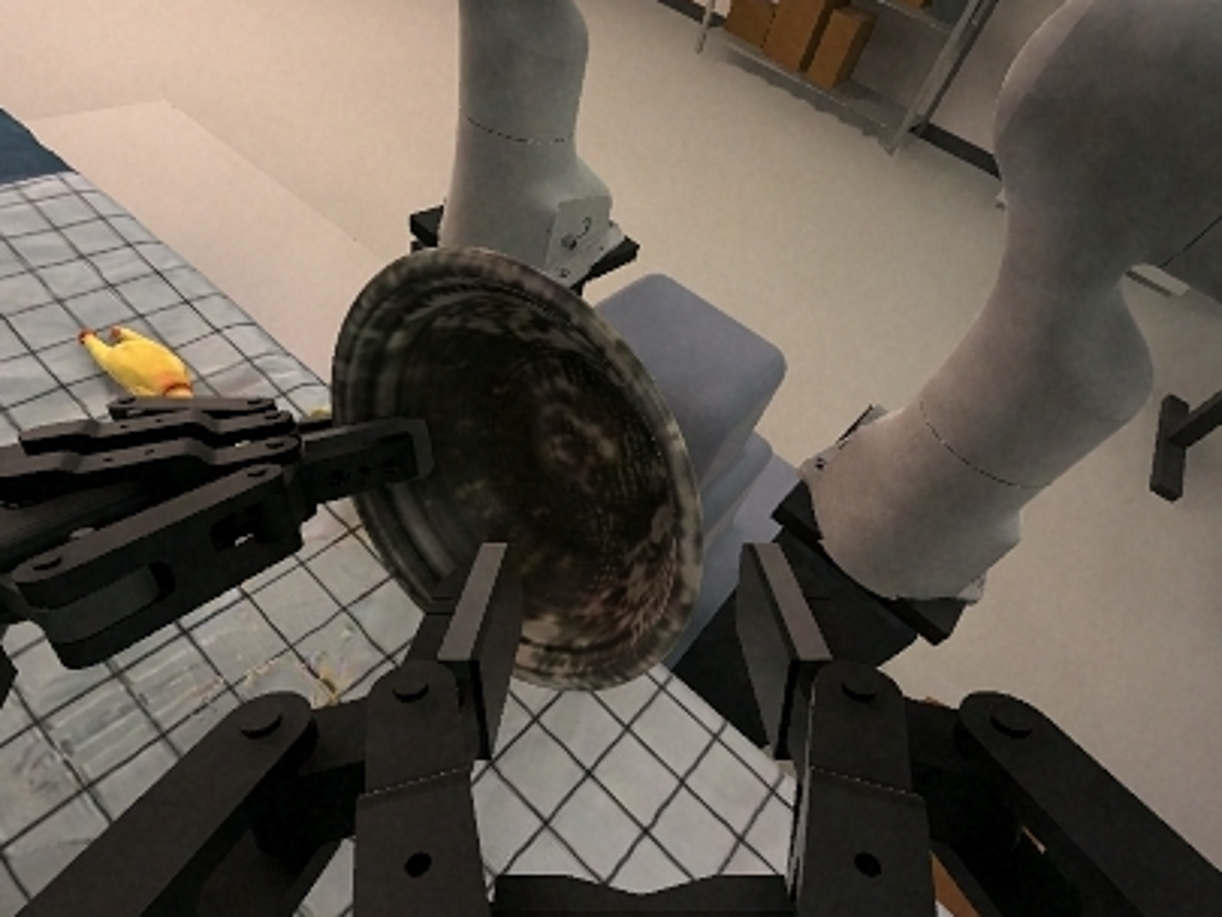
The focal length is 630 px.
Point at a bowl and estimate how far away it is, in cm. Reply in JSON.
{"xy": [514, 402], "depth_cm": 21.5}
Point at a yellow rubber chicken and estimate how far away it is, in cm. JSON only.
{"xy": [152, 363], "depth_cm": 47.3}
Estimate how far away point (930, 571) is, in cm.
49.8
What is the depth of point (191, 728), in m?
0.357
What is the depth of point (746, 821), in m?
0.395
